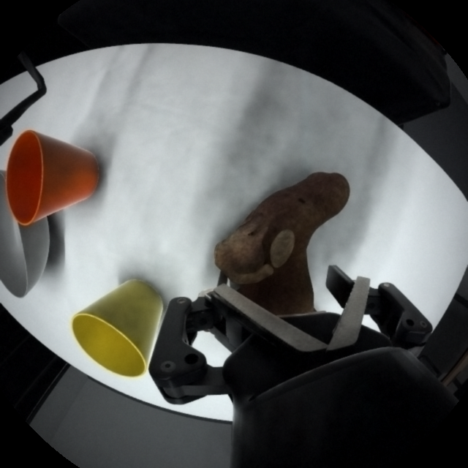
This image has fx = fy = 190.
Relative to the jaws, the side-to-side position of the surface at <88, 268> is 22.2cm left.
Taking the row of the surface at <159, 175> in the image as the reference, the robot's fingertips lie below it.
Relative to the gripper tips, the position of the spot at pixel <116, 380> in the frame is lower.
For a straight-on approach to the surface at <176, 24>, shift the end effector 11.5cm left and 30.4cm up.
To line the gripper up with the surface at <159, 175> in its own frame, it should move 10.9cm left and 8.6cm up.
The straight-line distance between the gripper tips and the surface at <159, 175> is 14.0cm.
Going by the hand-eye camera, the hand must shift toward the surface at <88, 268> down.
